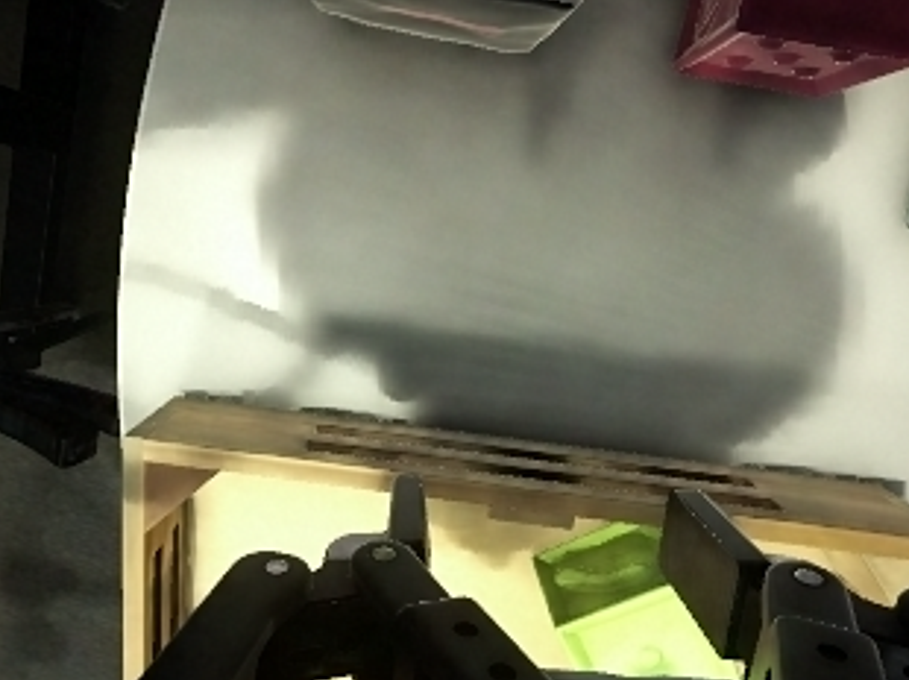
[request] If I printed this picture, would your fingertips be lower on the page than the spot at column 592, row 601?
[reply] No
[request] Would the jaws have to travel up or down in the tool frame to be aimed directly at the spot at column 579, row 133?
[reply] Up
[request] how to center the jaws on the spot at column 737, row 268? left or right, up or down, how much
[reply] Right: 3.6 inches, up: 1.9 inches
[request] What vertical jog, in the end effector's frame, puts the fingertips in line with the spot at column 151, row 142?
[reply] Up: 3.7 inches
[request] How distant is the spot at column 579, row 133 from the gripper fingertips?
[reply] 6.0 inches
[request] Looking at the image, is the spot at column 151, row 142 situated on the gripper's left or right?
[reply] Left
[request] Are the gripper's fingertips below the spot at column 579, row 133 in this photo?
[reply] Yes
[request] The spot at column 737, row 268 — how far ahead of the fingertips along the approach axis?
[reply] 4.5 inches
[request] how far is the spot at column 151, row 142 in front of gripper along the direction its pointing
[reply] 4.6 inches
